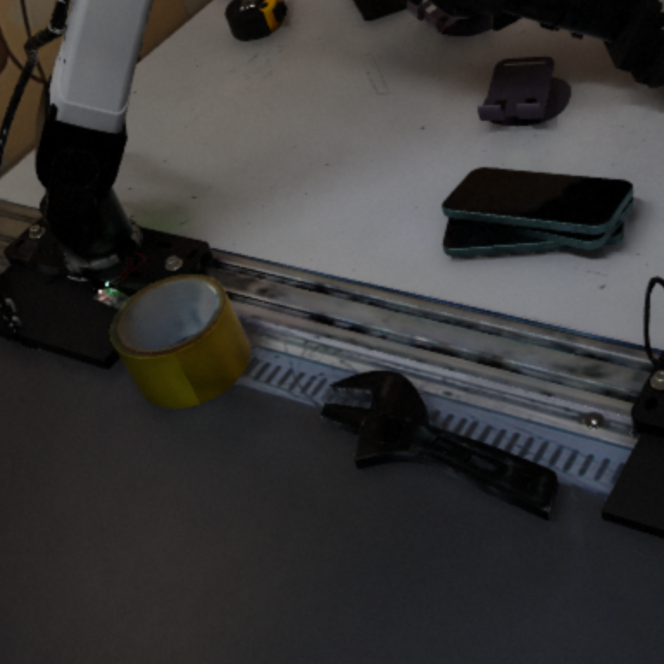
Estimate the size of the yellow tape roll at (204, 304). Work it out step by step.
True size ~ 8.9 cm
Edges: (126, 369), (236, 314)
Size in the image = sqrt((236 - 126)**2 + (369 - 314)**2) = 123 px
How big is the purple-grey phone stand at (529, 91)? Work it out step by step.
True size ~ 8.0 cm
Edges: (488, 91), (570, 91)
Size in the image = 570 - 488 = 82 px
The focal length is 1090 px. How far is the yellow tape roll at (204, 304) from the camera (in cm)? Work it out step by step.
Distance from the camera = focal length * true size / size in the image = 1090 * 8.9 / 123 = 78.9 cm
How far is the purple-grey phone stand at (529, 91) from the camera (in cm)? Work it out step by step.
Distance from the camera = focal length * true size / size in the image = 1090 * 8.0 / 82 = 106.3 cm
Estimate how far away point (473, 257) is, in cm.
87.9
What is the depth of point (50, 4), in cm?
121.8
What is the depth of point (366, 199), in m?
0.967
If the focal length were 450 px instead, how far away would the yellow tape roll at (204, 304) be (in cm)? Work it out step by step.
Distance from the camera = focal length * true size / size in the image = 450 * 8.9 / 123 = 32.6 cm
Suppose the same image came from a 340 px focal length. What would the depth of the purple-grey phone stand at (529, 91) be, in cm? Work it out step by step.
Distance from the camera = focal length * true size / size in the image = 340 * 8.0 / 82 = 33.2 cm
